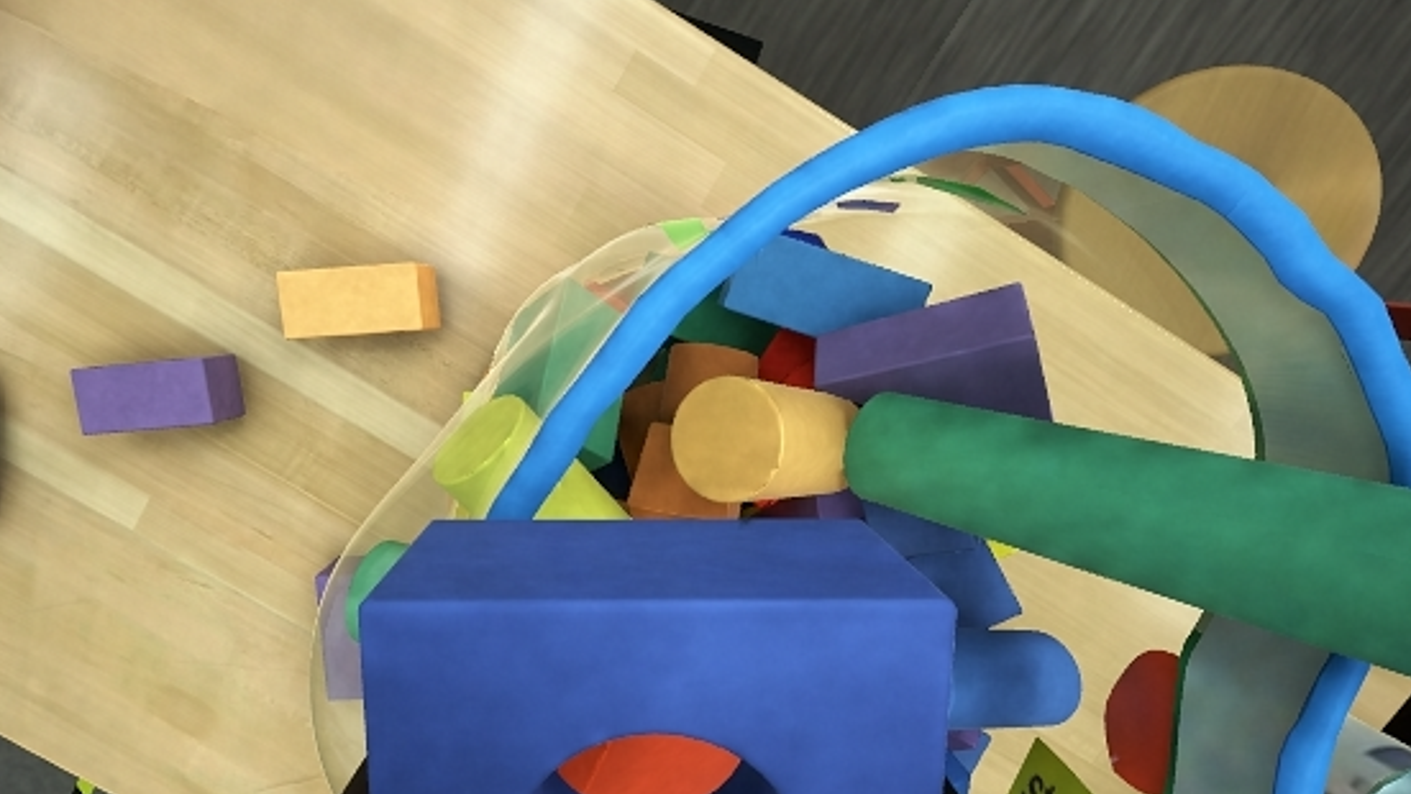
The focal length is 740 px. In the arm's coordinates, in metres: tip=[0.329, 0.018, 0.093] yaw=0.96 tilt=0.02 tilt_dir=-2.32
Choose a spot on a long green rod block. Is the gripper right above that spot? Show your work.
Long green rod block: at (1033, 480)
Spot straight below the gripper: (638, 516)
Error right in the picture ≈ 0.108 m
Error up in the picture ≈ 0.030 m
Picture right, in the arm's axes = (cos(yaw), sin(yaw)) = (cos(0.96), sin(0.96)) = (0.574, 0.819)
Picture up, in the arm's axes = (-sin(yaw), cos(yaw)) = (-0.819, 0.574)
Move = error right * picture right + error up * picture up = 0.108 * (0.574, 0.819) + 0.030 * (-0.819, 0.574) = (0.037, 0.106) m
Goal = tip + move = (0.329, 0.018) + (0.037, 0.106) = (0.366, 0.124) m
Length of the move = sqrt(0.037^2 + 0.106^2) = 0.112 m
Lined up (within 0.02 m)? 0.112 >= 0.02, so no
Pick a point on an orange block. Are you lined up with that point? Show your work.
Orange block: at (411, 303)
Spot straight below the gripper: (638, 516)
Error right in the picture ≈ -0.121 m
Error up in the picture ≈ 0.080 m
Picture right, in the arm's axes = (cos(yaw), sin(yaw)) = (cos(0.96), sin(0.96)) = (0.574, 0.819)
Picture up, in the arm's axes = (-sin(yaw), cos(yaw)) = (-0.819, 0.574)
Move = error right * picture right + error up * picture up = -0.121 * (0.574, 0.819) + 0.080 * (-0.819, 0.574) = (-0.135, -0.053) m
Goal = tip + move = (0.329, 0.018) + (-0.135, -0.053) = (0.194, -0.035) m
Length of the move = sqrt((-0.135)^2 + (-0.053)^2) = 0.145 m
Lined up (within 0.02 m)? 0.145 >= 0.02, so no
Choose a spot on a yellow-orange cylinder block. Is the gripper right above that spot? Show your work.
Yellow-orange cylinder block: at (772, 459)
Spot straight below the gripper: (638, 516)
Error right in the picture ≈ 0.038 m
Error up in the picture ≈ 0.034 m
Picture right, in the arm's axes = (cos(yaw), sin(yaw)) = (cos(0.96), sin(0.96)) = (0.574, 0.819)
Picture up, in the arm's axes = (-sin(yaw), cos(yaw)) = (-0.819, 0.574)
Move = error right * picture right + error up * picture up = 0.038 * (0.574, 0.819) + 0.034 * (-0.819, 0.574) = (-0.006, 0.051) m
Goal = tip + move = (0.329, 0.018) + (-0.006, 0.051) = (0.323, 0.069) m
Length of the move = sqrt((-0.006)^2 + 0.051^2) = 0.051 m
Lined up (within 0.02 m)? 0.051 >= 0.02, so no
